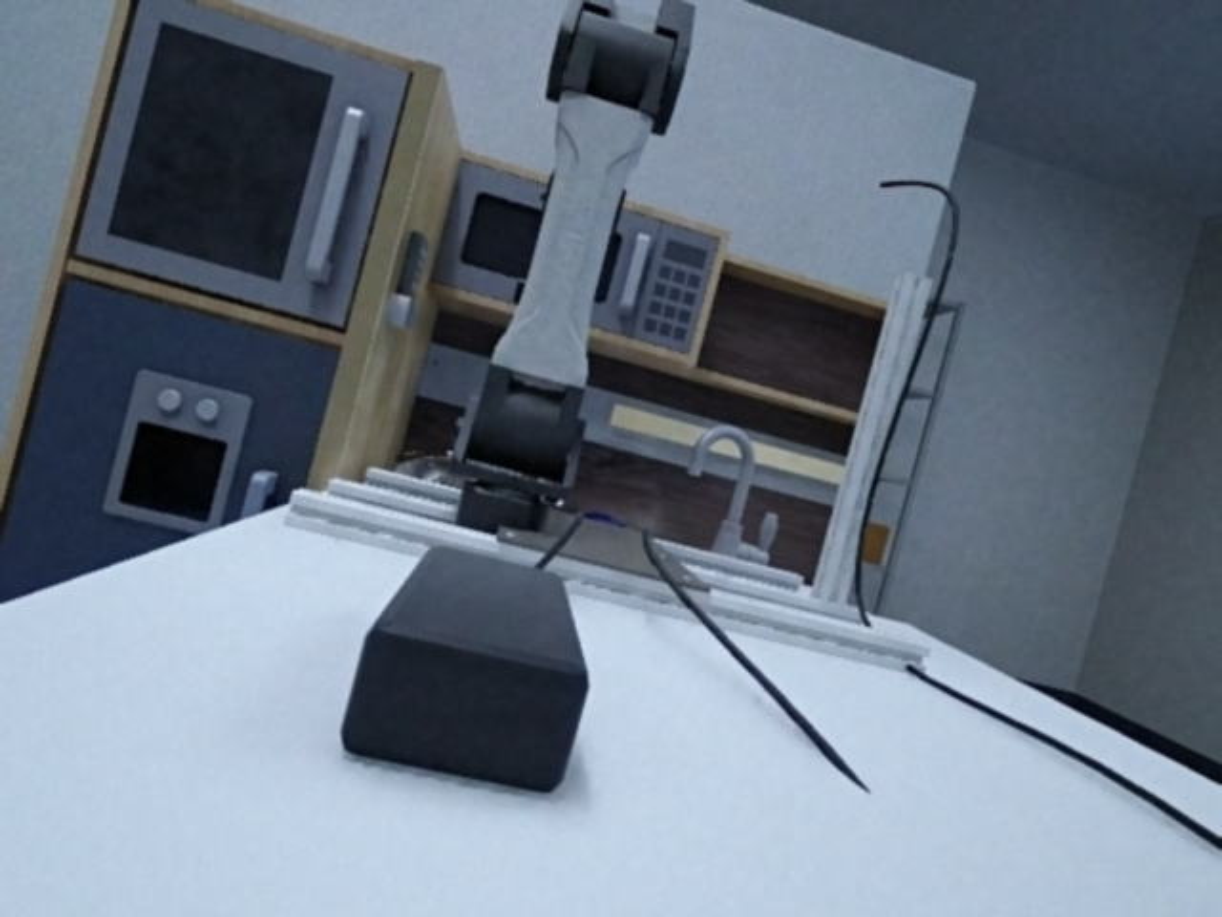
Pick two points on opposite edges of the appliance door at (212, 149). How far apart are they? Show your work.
Real size ≈ 25.3 cm
Opposite edges: (108, 121), (379, 195)
Apparent size = √((379 - 108)² + (195 - 121)²) = 281 px
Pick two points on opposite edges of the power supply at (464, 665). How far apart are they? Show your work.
Real size ≈ 5.6 cm
Opposite edges: (362, 641), (586, 695)
Apparent size = √((586 - 362)² + (695 - 641)²) = 230 px
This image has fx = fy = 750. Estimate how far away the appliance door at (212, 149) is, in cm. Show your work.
Depth = focal length × real size / apparent size = 750 × 25.3 / 281 = 67.5 cm
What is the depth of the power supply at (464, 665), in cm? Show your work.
Depth = focal length × real size / apparent size = 750 × 5.6 / 230 = 18.3 cm
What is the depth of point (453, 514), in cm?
52.1
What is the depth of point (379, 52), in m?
0.73
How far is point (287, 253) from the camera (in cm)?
72.8
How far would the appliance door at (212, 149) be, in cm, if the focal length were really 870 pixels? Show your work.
Depth = focal length × real size / apparent size = 870 × 25.3 / 281 = 78.3 cm
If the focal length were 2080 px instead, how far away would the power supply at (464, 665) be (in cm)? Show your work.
Depth = focal length × real size / apparent size = 2080 × 5.6 / 230 = 50.6 cm
